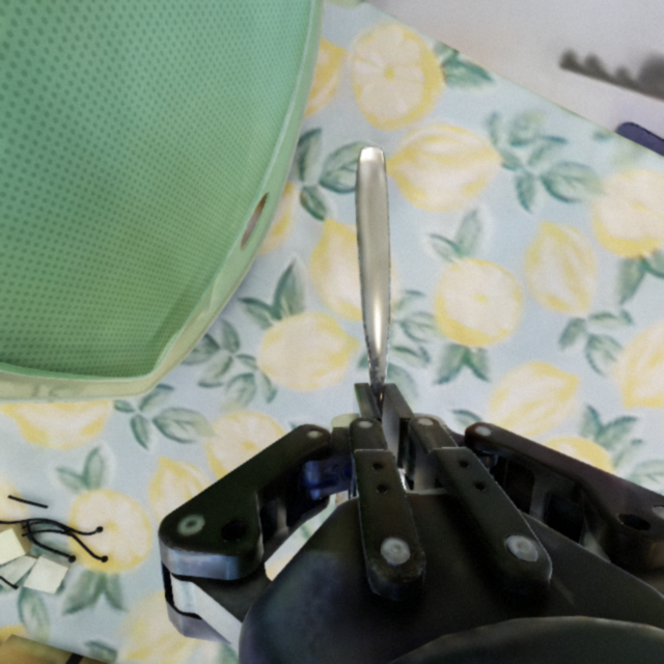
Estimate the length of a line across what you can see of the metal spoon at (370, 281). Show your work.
True size ≈ 1.5 cm
Endpoints: (359, 282), (390, 280)
Size in pixels = √((390 − 359)² + (282 − 280)²) = 31 px
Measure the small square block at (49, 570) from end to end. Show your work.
True size ≈ 3.1 cm
Endpoints: (38, 590), (56, 559)
Size in pixels = √((56 − 38)² + (590 − 559)²) = 36 px
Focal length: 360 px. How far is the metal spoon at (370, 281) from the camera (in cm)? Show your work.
Distance from the camera = focal length × true size / size in pixels = 360 × 1.5 / 31 = 17.4 cm
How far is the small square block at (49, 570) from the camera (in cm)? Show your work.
Distance from the camera = focal length × true size / size in pixels = 360 × 3.1 / 36 = 31.0 cm
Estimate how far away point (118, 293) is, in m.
0.178
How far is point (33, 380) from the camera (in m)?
0.166
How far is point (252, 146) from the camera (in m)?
0.220
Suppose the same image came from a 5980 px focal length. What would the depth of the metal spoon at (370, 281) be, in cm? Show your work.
Distance from the camera = focal length × true size / size in pixels = 5980 × 1.5 / 31 = 289.4 cm
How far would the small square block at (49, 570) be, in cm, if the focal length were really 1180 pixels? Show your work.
Distance from the camera = focal length × true size / size in pixels = 1180 × 3.1 / 36 = 101.6 cm
